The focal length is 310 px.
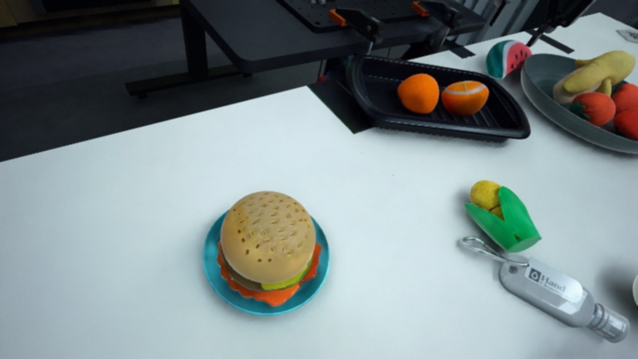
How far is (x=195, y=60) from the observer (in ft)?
4.736

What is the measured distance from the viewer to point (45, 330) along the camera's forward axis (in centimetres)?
19.6

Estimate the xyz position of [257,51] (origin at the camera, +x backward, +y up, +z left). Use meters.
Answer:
(-0.422, 0.174, 0.084)

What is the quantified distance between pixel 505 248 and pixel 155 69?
179.7cm

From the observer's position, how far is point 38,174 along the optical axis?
264 millimetres

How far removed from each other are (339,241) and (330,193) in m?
0.054

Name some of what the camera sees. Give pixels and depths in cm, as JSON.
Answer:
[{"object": "toy hamburger", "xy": [278, 251], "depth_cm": 19.3}, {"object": "yellow toy banana", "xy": [612, 73], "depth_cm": 48.2}, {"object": "yellow green toy food", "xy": [488, 203], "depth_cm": 30.5}, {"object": "small bottle", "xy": [527, 282], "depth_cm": 27.2}, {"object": "orange toy fruit", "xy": [473, 95], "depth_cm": 40.8}]

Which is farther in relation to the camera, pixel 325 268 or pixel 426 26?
pixel 426 26

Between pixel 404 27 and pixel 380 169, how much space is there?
364 millimetres

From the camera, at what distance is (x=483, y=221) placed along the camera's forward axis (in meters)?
0.304

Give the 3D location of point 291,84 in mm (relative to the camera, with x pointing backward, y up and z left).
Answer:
(-1775, 542, 159)

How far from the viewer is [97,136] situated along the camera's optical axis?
126.6 cm

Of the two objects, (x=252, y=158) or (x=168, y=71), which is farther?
(x=168, y=71)

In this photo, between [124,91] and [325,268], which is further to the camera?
[124,91]

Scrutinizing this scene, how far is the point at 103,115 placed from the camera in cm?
134.7

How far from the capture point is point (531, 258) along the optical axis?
0.922ft

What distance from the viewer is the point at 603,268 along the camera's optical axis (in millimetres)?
318

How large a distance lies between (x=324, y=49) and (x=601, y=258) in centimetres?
42.4
